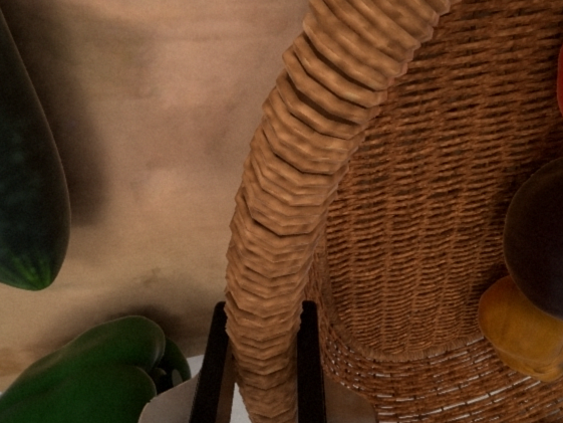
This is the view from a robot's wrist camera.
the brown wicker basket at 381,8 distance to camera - 49 millimeters
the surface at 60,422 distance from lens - 152 millimeters
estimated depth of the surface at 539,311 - 211 millimeters
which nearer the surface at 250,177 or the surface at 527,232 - the surface at 250,177
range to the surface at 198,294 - 206 millimeters
